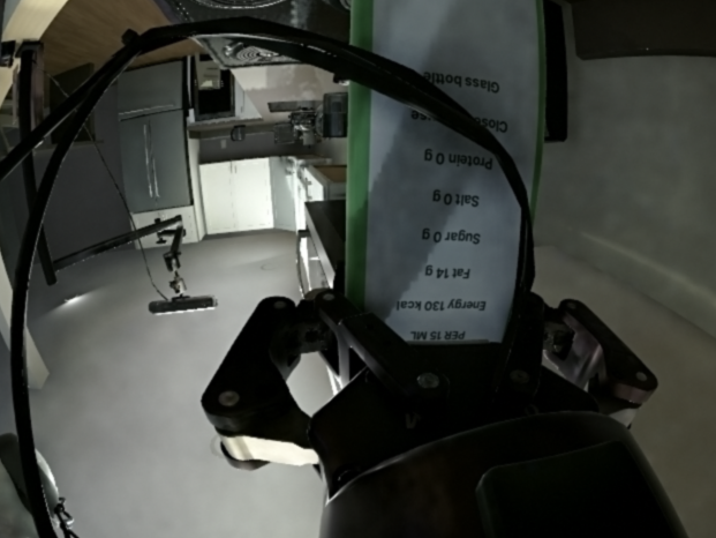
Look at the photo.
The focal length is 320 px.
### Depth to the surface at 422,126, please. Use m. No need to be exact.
around 0.09 m

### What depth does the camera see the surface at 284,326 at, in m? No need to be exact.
around 0.11 m

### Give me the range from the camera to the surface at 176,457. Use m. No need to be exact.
around 1.14 m

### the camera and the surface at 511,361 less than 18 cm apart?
yes

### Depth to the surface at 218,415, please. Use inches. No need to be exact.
around 3 in

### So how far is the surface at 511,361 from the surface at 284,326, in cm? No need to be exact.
around 7 cm

